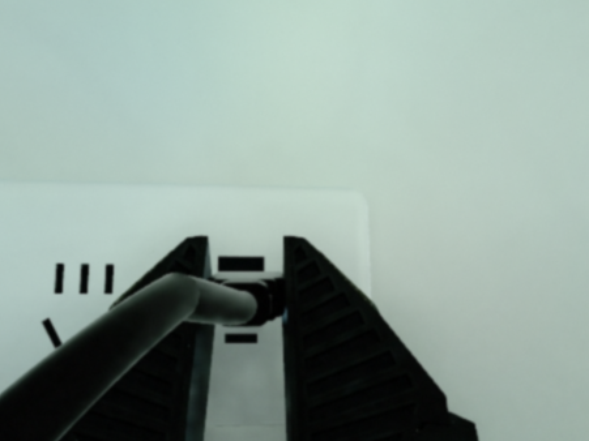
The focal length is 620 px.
Relative to the camera, the black usb cable @ (90, 373) sits at a depth of 5 centimeters.
Looking at point (440, 411) and point (272, 58), the camera sits closer to point (440, 411).
Relative to the camera, point (26, 343) sits at a depth of 16 centimeters.
The 3D distance between point (51, 129) and the black usb cable @ (90, 373) comes to 14 centimeters.
The 3D distance between point (26, 343) and point (440, 411) comes to 11 centimeters.
The range from the camera to point (537, 258) is 18 centimeters.
The photo places point (421, 214) at a depth of 18 centimeters.
Point (421, 214) lies at a distance from point (537, 196) of about 4 centimeters.
